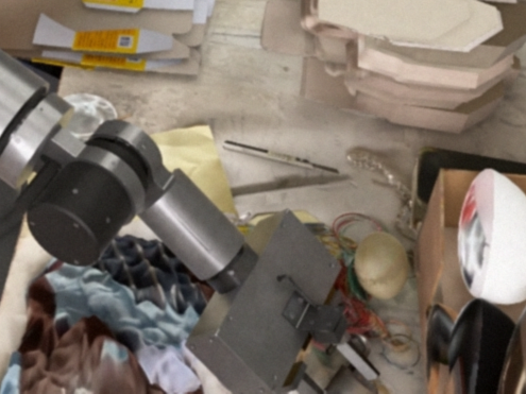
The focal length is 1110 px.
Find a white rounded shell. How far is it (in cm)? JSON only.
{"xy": [502, 213], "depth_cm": 93.2}
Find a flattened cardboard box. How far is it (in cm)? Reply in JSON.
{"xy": [114, 14], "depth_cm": 130.8}
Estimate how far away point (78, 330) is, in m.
0.973
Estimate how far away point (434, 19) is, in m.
1.136
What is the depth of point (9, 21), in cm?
128.8
